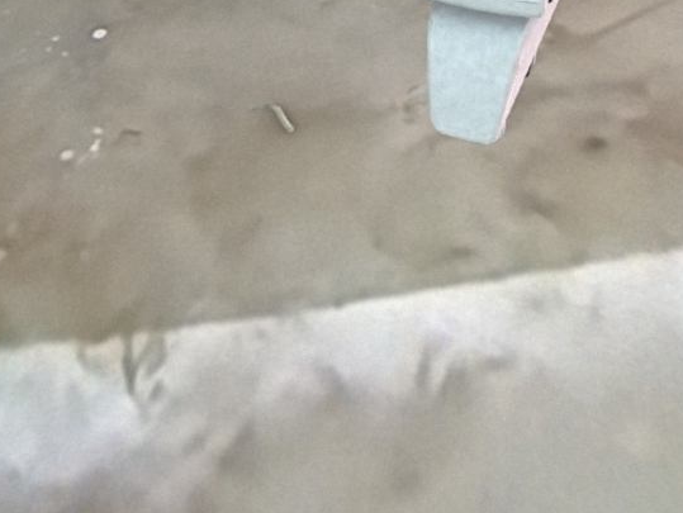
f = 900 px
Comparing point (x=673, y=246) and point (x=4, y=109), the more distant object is point (x=4, y=109).
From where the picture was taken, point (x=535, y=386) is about 52.5 centimetres away.
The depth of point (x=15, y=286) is 61.7 centimetres.
